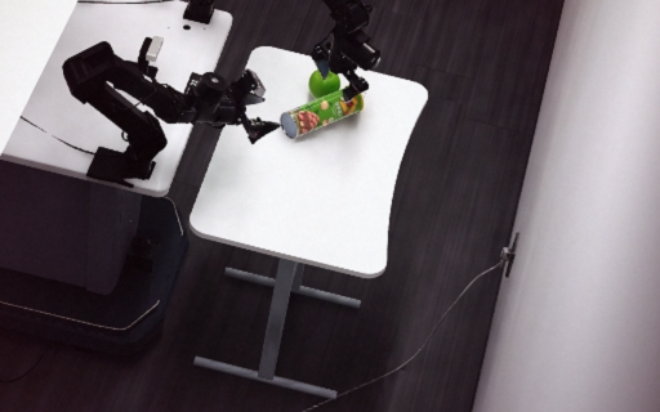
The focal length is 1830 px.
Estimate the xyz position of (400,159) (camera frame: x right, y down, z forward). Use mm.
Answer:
(171, -114, 4449)

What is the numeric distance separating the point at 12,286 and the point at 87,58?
0.962 metres

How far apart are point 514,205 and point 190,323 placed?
1.104 meters

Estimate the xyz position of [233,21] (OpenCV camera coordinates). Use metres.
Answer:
(-0.305, -0.587, 5.814)

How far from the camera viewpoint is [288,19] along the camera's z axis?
5.860 m

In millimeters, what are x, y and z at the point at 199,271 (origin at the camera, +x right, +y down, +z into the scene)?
(-357, 178, 4998)

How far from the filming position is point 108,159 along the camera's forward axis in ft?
13.629

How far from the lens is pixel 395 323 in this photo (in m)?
4.966

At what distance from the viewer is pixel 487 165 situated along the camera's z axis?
5495mm

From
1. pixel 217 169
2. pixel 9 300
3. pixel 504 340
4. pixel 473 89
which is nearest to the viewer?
pixel 504 340

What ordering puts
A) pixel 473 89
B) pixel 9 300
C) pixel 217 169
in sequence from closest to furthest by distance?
pixel 217 169, pixel 9 300, pixel 473 89

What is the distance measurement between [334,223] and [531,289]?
779 millimetres

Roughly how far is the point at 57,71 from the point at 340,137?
0.702 metres

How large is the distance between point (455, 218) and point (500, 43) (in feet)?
2.857

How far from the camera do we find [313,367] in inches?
189.26

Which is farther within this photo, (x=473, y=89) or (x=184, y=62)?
(x=473, y=89)

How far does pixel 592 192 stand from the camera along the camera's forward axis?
107.78 inches

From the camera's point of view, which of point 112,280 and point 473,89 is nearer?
point 112,280

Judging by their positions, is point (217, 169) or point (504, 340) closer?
point (504, 340)

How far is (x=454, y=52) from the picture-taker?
587.0 cm

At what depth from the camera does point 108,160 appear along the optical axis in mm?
4151

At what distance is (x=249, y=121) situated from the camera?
13.428 ft

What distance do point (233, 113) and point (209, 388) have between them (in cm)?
90.4
